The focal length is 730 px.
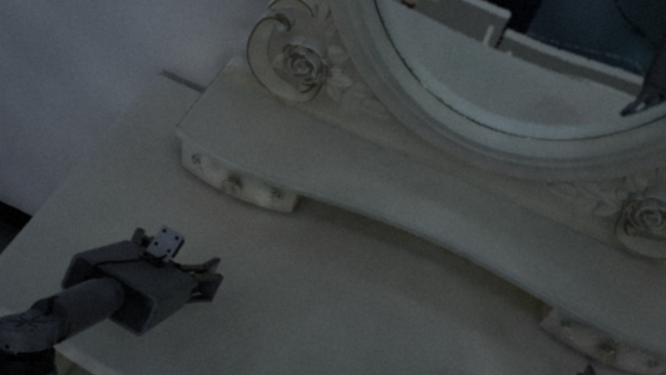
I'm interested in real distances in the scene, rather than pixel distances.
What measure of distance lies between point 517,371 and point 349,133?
0.404 meters

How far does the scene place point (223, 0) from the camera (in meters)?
1.050

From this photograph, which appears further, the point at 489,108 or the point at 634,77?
the point at 489,108

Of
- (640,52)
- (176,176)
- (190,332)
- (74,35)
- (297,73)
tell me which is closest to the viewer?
(640,52)

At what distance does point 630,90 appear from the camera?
33.88 inches

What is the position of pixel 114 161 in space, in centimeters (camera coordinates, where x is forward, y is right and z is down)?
(106.0, -31.3, -3.8)

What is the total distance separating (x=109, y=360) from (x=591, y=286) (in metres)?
0.625

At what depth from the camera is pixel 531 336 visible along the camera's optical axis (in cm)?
101.1

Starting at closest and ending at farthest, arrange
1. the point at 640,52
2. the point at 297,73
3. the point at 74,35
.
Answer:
the point at 640,52 < the point at 297,73 < the point at 74,35

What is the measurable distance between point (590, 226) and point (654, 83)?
0.808 feet

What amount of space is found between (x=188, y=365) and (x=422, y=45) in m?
0.491

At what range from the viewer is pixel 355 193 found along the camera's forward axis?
99.4 centimetres

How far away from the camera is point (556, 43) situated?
2.801 ft

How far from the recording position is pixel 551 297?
950 mm

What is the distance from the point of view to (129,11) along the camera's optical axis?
1.141 m

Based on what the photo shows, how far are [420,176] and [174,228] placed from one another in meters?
0.350

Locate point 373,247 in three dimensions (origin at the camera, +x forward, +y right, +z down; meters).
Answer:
(1.053, 0.058, 0.087)

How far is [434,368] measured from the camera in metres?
0.954

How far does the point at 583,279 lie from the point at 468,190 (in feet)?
0.648

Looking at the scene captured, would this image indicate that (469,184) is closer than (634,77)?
No

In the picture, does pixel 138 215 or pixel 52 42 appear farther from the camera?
pixel 52 42

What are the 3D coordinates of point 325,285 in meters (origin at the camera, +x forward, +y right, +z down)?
(0.999, -0.010, 0.134)

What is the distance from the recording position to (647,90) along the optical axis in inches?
33.53
